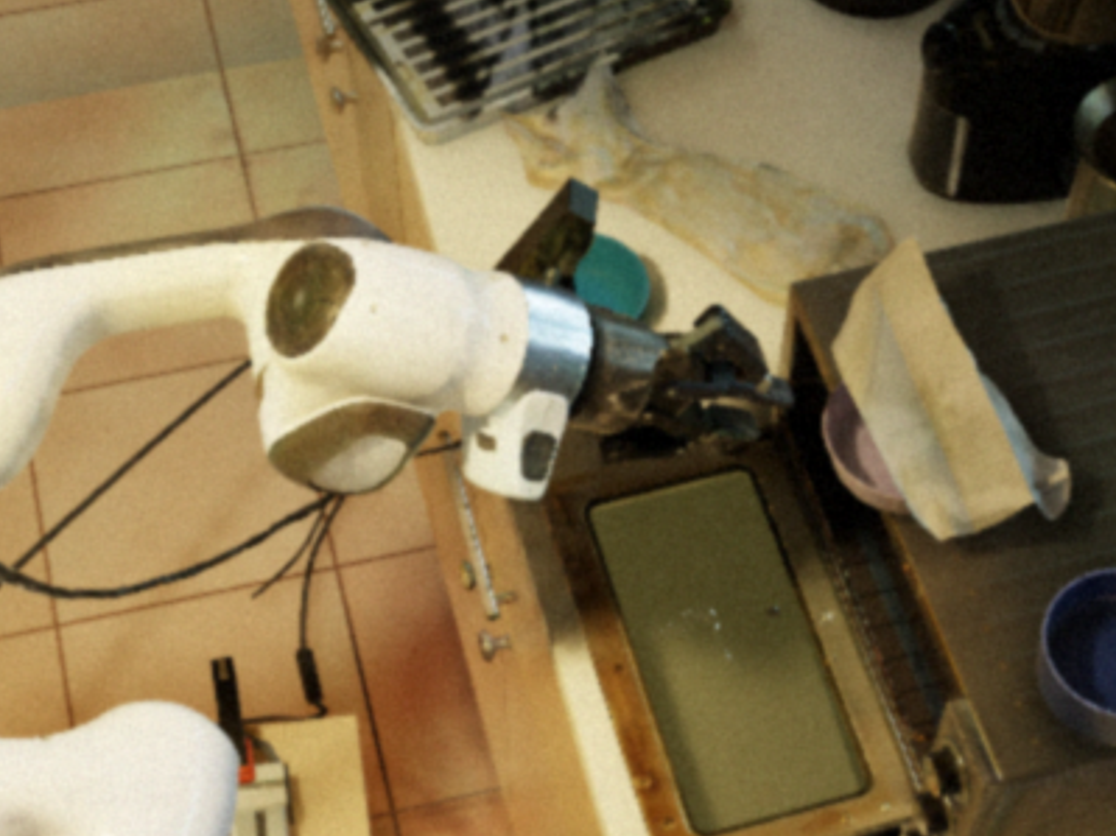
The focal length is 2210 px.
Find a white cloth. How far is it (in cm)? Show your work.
Position in the image: (963, 485)
Edges: (878, 447), (984, 376)
Size in the image = sqrt((984 - 878)^2 + (447 - 376)^2) = 128 px
True size: about 8.3 cm
Distance from the camera = focal length * true size / size in the image = 2210 * 8.3 / 128 = 143.3 cm
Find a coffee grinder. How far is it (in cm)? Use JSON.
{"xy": [1050, 9], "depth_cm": 178.0}
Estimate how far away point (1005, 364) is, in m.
1.553
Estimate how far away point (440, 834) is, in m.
2.654
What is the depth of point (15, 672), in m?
2.751
